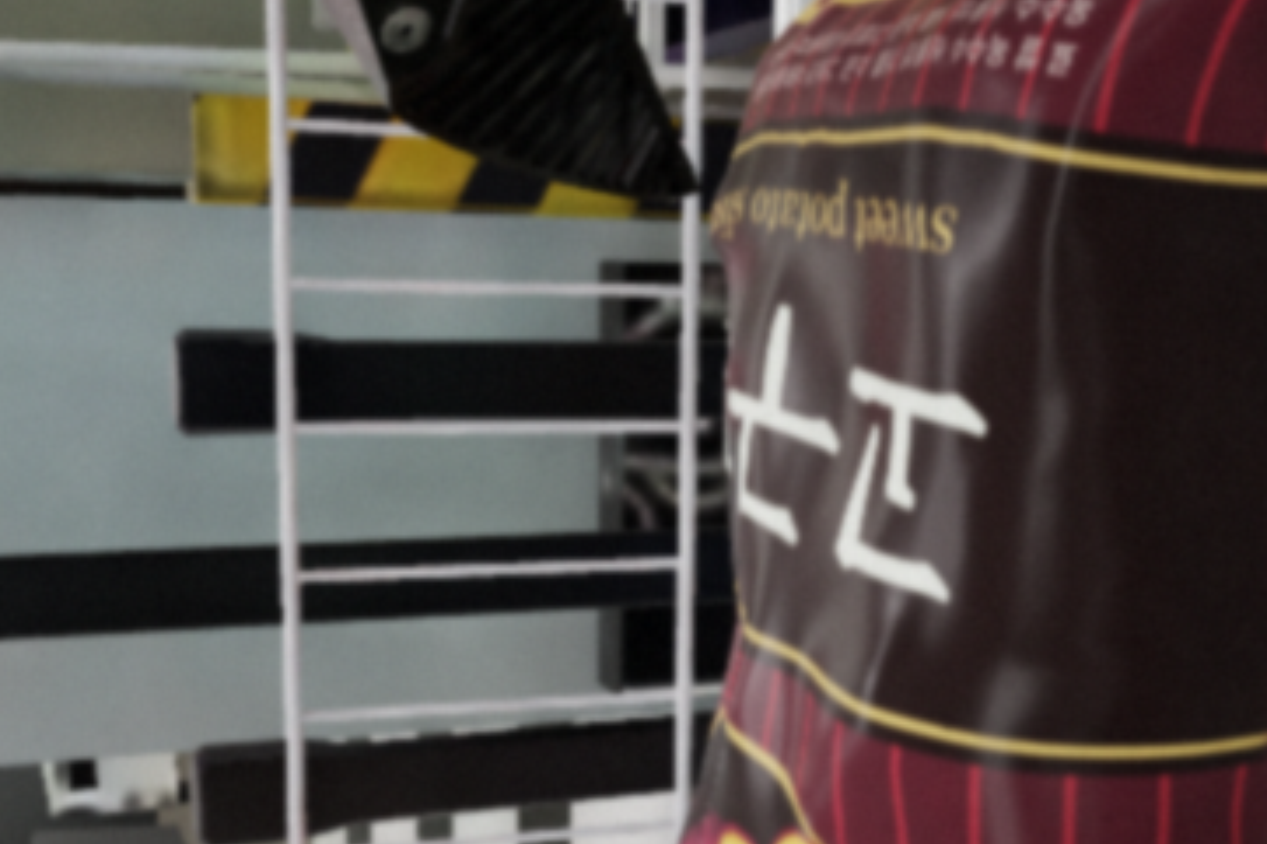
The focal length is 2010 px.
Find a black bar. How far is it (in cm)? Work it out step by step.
Location: (565, 775)
Edge pixels: (486, 732), (492, 811)
Size in pixels = sqrt((492 - 486)**2 + (811 - 732)**2) = 79 px
Real size ~ 6.4 cm
Depth = focal length * real size / size in pixels = 2010 * 6.4 / 79 = 162.8 cm
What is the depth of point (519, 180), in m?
1.90
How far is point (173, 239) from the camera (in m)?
2.00
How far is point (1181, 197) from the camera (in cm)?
19.2
